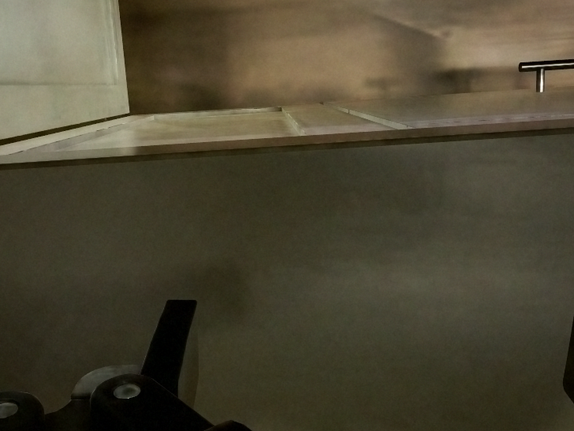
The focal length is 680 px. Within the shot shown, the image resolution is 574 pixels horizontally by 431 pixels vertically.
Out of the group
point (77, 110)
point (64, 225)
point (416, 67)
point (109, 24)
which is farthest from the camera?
point (416, 67)

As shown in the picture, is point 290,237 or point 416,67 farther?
point 416,67

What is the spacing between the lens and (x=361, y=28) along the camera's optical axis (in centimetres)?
112.9

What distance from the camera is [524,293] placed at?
0.242m

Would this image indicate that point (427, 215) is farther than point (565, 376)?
Yes

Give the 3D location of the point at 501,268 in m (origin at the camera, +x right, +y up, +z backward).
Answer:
(0.075, -0.019, -0.240)

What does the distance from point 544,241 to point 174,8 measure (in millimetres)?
979

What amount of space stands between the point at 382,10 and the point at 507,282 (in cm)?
95.7

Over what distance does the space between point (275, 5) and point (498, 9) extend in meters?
0.366

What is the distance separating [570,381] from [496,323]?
0.292ft

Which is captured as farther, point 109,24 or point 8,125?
point 109,24

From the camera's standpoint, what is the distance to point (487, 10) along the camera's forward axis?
1.131m

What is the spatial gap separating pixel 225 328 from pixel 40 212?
0.249ft

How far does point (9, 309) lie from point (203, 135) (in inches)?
13.85

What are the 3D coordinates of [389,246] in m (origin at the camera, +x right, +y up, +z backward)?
(0.035, -0.011, -0.237)

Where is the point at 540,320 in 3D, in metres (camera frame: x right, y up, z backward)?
(0.090, -0.037, -0.244)

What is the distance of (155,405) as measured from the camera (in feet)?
0.340

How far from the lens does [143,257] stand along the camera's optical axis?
0.235m

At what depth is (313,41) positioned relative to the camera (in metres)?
1.130

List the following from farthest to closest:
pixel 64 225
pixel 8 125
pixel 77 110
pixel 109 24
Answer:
pixel 109 24 → pixel 77 110 → pixel 8 125 → pixel 64 225

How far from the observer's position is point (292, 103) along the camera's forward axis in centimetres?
114.7

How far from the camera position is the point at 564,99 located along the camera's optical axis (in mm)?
633

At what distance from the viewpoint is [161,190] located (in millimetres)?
230
